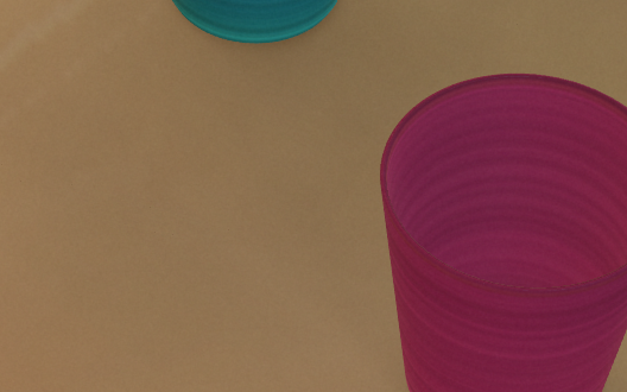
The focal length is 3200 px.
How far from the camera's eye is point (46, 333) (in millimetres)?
891

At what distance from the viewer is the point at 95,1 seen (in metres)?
0.98

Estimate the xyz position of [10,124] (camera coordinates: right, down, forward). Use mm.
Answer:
(-90, -21, 944)

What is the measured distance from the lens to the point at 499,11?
38.64 inches

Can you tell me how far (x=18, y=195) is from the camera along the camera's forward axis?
0.93 metres

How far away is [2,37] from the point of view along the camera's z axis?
3.174 ft

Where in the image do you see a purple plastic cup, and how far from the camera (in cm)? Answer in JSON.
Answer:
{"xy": [486, 194], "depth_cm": 87.4}

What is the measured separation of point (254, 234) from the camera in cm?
91.8

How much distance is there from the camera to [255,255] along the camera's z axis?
35.93 inches

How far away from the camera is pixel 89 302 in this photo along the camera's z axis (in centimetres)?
89.9

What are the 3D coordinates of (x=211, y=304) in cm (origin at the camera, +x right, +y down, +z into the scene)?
(-2.9, 3.1, 90.0)
